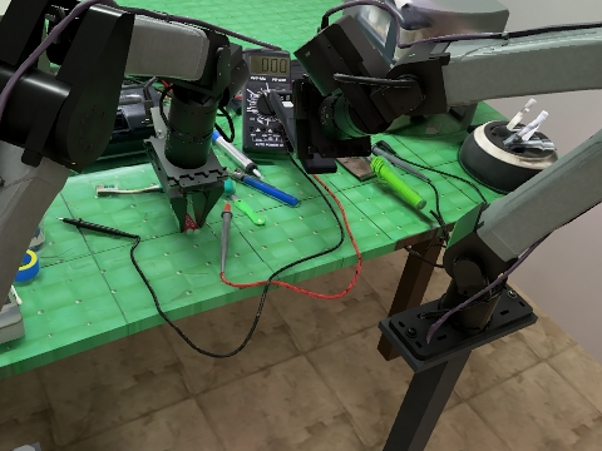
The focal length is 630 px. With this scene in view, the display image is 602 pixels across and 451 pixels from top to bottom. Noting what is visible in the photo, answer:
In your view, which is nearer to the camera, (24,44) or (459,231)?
(24,44)

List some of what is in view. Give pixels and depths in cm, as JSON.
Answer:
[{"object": "round black holder", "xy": [512, 152], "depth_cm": 107.5}, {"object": "grey multimeter probe", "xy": [230, 214], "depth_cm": 90.7}]

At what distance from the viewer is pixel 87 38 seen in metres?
0.48

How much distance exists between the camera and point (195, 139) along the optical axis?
782mm

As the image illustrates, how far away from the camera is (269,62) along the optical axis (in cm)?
107.7

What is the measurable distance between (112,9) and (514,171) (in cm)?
77.0

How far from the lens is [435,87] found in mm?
634

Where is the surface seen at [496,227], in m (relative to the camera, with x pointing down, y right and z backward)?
(0.002, 0.215, -0.695)

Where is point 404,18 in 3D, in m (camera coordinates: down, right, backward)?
(-0.343, 0.171, -1.046)

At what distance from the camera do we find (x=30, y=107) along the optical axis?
1.558 ft

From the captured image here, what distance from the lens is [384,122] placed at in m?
0.70

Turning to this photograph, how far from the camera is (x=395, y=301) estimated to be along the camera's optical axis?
1.63 metres

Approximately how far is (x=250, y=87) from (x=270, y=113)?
2.27 inches

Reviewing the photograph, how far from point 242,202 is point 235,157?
113mm

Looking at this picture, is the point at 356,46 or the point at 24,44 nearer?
the point at 24,44

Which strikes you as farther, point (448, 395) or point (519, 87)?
point (448, 395)

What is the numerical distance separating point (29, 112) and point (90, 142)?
5.0cm

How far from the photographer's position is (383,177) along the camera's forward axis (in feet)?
3.30
